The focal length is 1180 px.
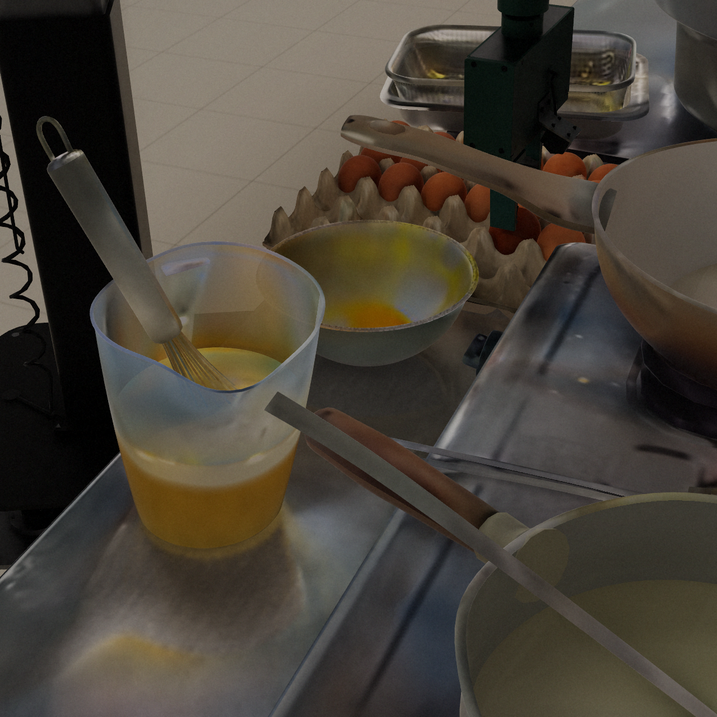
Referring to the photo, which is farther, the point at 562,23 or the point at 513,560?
the point at 562,23

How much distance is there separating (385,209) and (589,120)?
1.131 ft

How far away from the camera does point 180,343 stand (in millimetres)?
825

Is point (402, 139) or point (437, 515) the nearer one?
point (437, 515)

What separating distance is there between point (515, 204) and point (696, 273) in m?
0.253

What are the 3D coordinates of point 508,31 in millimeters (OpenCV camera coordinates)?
(128, -277, 1006)

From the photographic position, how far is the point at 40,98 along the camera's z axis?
4.735ft

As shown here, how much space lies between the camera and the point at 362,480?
582 mm

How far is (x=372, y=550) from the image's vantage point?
2.208 feet

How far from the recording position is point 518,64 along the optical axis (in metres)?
0.966

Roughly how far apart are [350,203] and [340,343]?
268mm

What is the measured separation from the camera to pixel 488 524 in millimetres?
516

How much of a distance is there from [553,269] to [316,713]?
0.480 metres

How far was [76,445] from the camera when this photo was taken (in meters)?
1.692

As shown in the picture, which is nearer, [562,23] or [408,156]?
[408,156]

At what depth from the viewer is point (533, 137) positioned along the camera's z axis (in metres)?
1.046

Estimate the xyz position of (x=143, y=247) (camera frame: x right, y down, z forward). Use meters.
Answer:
(-0.291, -0.151, 1.607)
